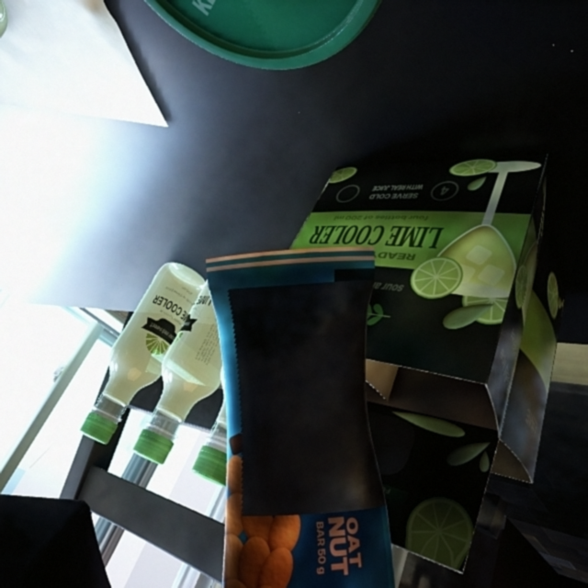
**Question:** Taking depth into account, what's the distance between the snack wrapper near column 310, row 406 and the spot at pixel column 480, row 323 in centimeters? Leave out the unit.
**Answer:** 8.5

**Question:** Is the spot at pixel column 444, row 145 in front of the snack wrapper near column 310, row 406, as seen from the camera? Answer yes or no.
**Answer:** no

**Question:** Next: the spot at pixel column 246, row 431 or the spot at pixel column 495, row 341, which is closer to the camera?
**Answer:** spot at pixel column 246, row 431

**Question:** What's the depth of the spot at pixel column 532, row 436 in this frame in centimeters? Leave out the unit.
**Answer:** 24.5

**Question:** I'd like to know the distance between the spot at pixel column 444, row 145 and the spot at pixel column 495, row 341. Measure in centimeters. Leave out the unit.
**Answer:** 10.5

